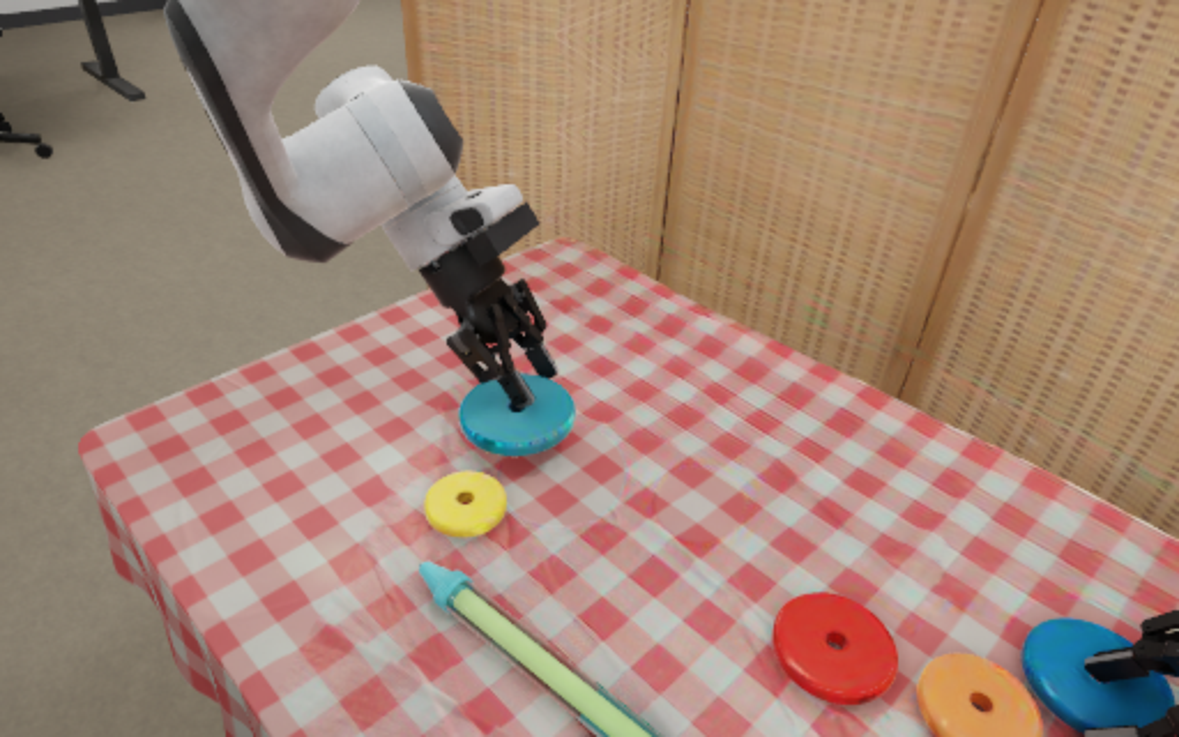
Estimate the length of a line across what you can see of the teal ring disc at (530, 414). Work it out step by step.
Physical size ≈ 11.6 cm
Opposite edges: (458, 414), (575, 414)
Size in pixels = 575 − 458 = 117 px
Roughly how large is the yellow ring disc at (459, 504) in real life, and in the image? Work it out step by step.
Physical size ≈ 7.7 cm
Opposite edges: (423, 504), (506, 504)
Size in pixels = 506 − 423 = 83 px
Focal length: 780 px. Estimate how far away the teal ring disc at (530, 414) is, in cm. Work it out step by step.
Distance = focal length × physical size ÷ size in pixels = 780 × 11.6 ÷ 117 = 77.3 cm
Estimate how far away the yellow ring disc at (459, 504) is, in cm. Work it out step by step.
Distance = focal length × physical size ÷ size in pixels = 780 × 7.7 ÷ 83 = 72.4 cm
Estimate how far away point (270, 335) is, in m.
2.200
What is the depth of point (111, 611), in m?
1.463
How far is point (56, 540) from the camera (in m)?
1.592
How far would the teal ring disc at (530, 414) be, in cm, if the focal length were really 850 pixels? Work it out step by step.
Distance = focal length × physical size ÷ size in pixels = 850 × 11.6 ÷ 117 = 84.3 cm
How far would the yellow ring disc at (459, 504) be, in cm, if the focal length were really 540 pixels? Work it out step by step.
Distance = focal length × physical size ÷ size in pixels = 540 × 7.7 ÷ 83 = 50.1 cm
